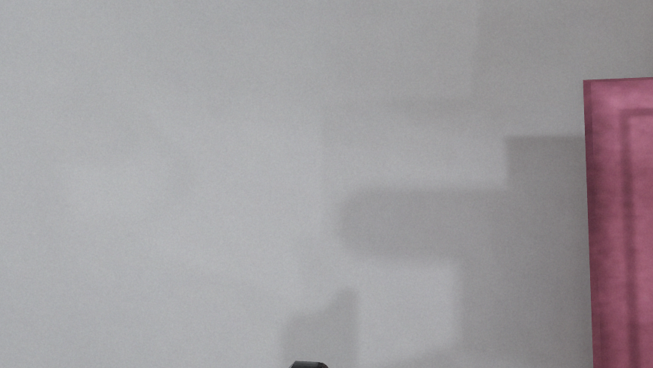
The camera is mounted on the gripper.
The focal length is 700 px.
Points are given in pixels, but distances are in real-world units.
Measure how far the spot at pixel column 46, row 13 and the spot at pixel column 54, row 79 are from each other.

2.7 centimetres

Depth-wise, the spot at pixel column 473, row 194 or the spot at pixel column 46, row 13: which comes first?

the spot at pixel column 473, row 194

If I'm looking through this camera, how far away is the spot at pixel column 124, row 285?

27.1 centimetres

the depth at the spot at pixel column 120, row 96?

28.2 centimetres

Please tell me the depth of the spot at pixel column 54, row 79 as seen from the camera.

28.8 centimetres

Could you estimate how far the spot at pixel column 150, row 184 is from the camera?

27.5 centimetres

